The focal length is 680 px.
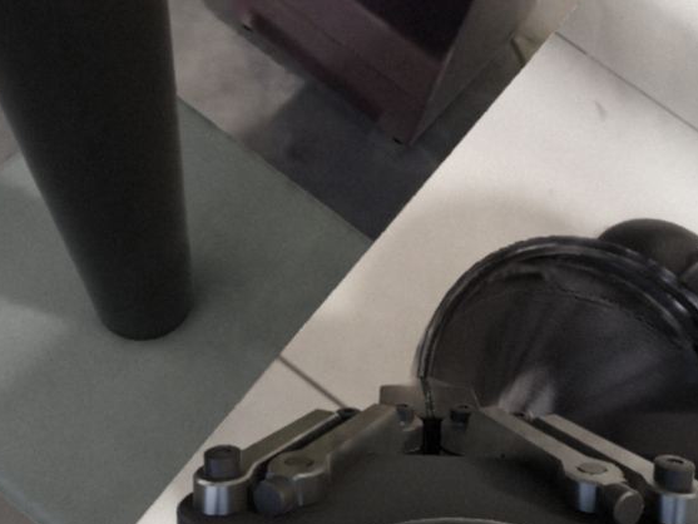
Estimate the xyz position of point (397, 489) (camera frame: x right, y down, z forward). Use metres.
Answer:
(0.009, 0.042, 0.124)

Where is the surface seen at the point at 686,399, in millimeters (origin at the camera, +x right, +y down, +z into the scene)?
(135, 55, 263)

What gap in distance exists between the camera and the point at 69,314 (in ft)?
2.979

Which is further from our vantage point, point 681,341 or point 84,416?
point 84,416

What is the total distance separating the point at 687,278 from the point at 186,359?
0.684 metres

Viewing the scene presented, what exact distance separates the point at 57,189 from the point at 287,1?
853 mm

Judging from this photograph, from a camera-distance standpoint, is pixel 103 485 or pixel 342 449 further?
pixel 103 485

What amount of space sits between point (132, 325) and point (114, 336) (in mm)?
68

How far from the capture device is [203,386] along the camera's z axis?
0.897 meters

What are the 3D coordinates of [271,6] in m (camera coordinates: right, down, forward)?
(-0.153, -0.503, 1.343)

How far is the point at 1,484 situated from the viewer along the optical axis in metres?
0.815

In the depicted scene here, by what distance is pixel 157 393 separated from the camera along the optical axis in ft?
2.902

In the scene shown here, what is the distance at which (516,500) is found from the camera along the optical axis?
4.73 inches

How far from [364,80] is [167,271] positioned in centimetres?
71.2

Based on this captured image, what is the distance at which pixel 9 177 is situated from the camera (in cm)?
97.3

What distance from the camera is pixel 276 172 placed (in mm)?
1054

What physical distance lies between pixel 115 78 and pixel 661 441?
0.385 metres

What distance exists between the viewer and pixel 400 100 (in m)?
1.293

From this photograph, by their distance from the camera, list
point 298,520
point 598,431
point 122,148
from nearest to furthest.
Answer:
point 298,520 → point 598,431 → point 122,148

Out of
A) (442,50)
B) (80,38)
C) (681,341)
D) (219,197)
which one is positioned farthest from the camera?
(442,50)

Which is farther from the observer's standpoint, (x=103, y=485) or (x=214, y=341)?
(x=214, y=341)

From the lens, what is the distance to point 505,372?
0.300 meters

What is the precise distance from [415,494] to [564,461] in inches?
1.09
